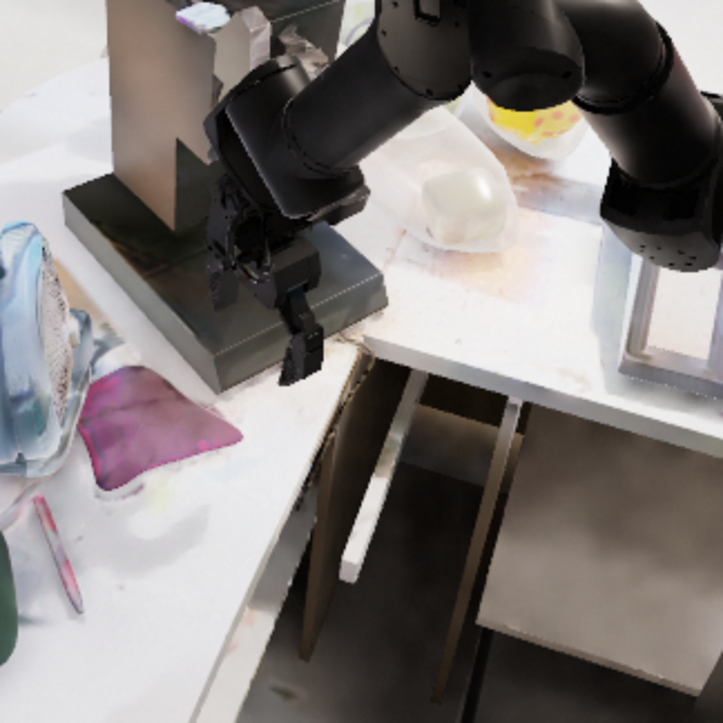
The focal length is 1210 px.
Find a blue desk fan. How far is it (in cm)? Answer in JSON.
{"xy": [23, 306], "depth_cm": 115.1}
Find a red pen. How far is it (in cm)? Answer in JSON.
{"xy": [74, 594], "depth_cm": 115.6}
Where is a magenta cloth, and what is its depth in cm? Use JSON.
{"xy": [112, 427], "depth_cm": 132.1}
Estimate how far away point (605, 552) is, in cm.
161.7
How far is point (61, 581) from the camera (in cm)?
118.0
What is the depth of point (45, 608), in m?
1.157
